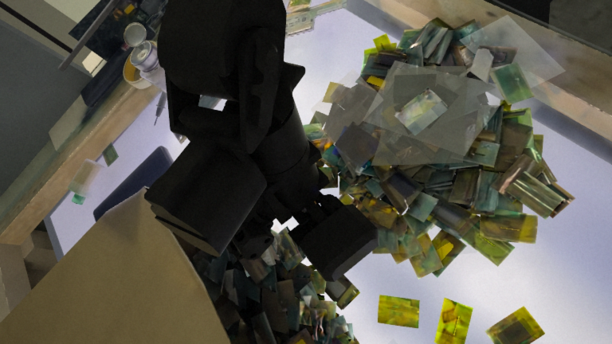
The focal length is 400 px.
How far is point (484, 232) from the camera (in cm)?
38.2
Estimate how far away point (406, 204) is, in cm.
41.1
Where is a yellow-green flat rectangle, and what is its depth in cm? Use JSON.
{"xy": [388, 310], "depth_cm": 40.6}
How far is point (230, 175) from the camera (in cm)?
26.2
